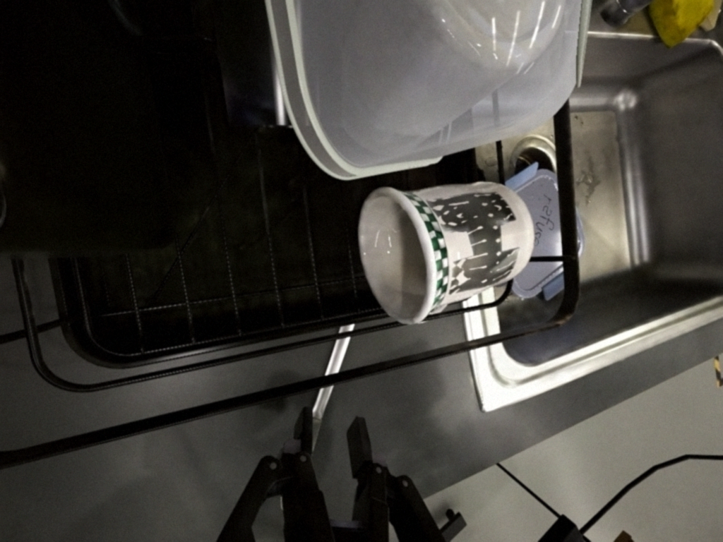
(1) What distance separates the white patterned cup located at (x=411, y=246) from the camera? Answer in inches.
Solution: 9.2 inches
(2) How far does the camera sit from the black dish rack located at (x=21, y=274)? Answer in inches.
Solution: 5.5 inches
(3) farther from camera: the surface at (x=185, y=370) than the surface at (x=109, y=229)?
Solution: Yes
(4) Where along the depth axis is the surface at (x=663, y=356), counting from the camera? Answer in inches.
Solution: 16.6 inches
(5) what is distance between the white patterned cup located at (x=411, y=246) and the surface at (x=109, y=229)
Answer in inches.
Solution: 7.0 inches
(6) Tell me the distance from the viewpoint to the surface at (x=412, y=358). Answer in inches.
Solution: 6.3 inches
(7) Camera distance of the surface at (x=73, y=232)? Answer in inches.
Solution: 4.0 inches
